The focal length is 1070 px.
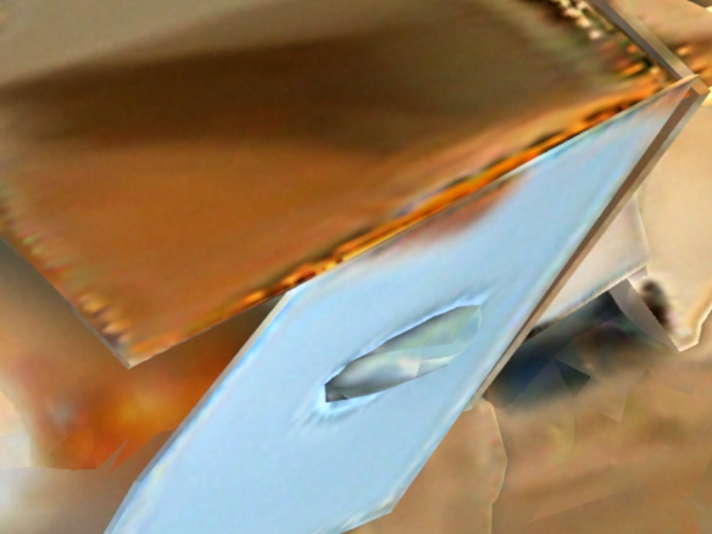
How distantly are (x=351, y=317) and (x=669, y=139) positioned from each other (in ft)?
0.201

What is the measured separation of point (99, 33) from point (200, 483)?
0.292 ft

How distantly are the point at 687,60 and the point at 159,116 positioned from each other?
93 mm

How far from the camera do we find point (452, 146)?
0.180m

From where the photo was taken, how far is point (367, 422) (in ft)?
0.666

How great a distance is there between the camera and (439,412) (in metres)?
0.214

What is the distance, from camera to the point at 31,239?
0.190m

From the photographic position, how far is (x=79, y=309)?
182mm

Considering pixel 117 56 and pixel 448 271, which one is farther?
pixel 117 56

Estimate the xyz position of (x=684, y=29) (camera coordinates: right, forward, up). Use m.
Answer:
(0.055, 0.181, 0.040)

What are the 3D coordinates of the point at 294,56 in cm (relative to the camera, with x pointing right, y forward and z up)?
(-1.1, 19.5, 3.8)

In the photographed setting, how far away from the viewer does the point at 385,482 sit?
0.740 feet

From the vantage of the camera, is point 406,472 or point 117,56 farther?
point 406,472

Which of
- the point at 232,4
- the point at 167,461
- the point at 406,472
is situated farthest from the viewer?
the point at 406,472

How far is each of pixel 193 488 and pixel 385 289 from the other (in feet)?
0.156

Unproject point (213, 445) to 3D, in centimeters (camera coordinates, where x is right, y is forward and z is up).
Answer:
(-2.3, 17.7, -2.9)

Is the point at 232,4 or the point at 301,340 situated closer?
the point at 301,340

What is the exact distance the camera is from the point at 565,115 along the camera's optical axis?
179mm

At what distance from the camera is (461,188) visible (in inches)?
6.96

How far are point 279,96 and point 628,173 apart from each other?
62 mm

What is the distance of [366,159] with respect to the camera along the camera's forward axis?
0.183 meters

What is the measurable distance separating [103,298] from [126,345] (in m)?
0.010

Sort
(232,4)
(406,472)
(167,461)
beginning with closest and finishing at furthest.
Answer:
(167,461) → (232,4) → (406,472)
